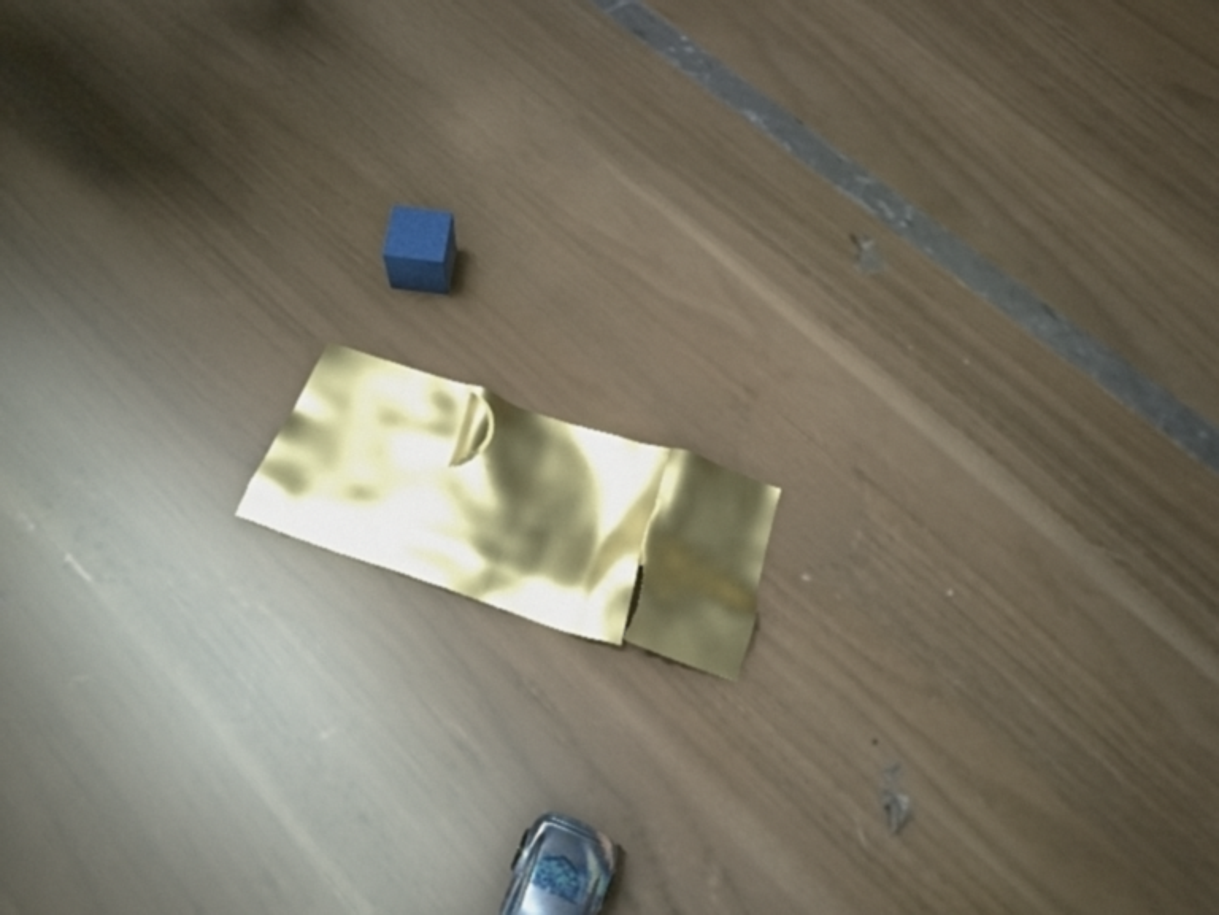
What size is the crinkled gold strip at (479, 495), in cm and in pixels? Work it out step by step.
Real size ≈ 19.6 cm
Edge pixels: (277, 433), (758, 581)
Size in the image = √((758 - 277)² + (581 - 433)²) = 503 px
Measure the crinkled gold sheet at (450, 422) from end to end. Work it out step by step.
Real size ≈ 3.4 cm
Edge pixels: (411, 449), (482, 402)
Size in the image = √((482 - 411)² + (449 - 402)²) = 85 px
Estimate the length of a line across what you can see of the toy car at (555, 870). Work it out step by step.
Real size ≈ 3.3 cm
Edge pixels: (513, 859), (610, 886)
Size in the image = √((610 - 513)² + (886 - 859)²) = 101 px
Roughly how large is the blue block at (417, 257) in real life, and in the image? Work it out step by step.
Real size ≈ 3.4 cm
Edge pixels: (414, 290), (424, 209)
Size in the image = √((424 - 414)² + (290 - 209)²) = 82 px
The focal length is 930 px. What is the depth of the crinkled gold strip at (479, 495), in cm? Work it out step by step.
Distance from the camera = focal length × real size / size in the image = 930 × 19.6 / 503 = 36.2 cm
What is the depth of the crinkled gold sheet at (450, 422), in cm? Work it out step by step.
Distance from the camera = focal length × real size / size in the image = 930 × 3.4 / 85 = 37.2 cm
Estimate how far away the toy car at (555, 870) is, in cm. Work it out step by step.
Distance from the camera = focal length × real size / size in the image = 930 × 3.3 / 101 = 30.4 cm
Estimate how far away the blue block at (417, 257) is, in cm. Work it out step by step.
Distance from the camera = focal length × real size / size in the image = 930 × 3.4 / 82 = 38.6 cm
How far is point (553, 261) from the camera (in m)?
0.410
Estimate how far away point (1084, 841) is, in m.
0.333
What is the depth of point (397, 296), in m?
0.396
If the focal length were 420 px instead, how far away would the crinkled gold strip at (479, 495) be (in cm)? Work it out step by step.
Distance from the camera = focal length × real size / size in the image = 420 × 19.6 / 503 = 16.4 cm
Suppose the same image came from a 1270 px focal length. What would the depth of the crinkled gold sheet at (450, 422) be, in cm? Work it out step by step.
Distance from the camera = focal length × real size / size in the image = 1270 × 3.4 / 85 = 50.8 cm
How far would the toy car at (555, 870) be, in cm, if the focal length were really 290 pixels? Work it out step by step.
Distance from the camera = focal length × real size / size in the image = 290 × 3.3 / 101 = 9.5 cm
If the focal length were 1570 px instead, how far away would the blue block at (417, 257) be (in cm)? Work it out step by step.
Distance from the camera = focal length × real size / size in the image = 1570 × 3.4 / 82 = 65.1 cm
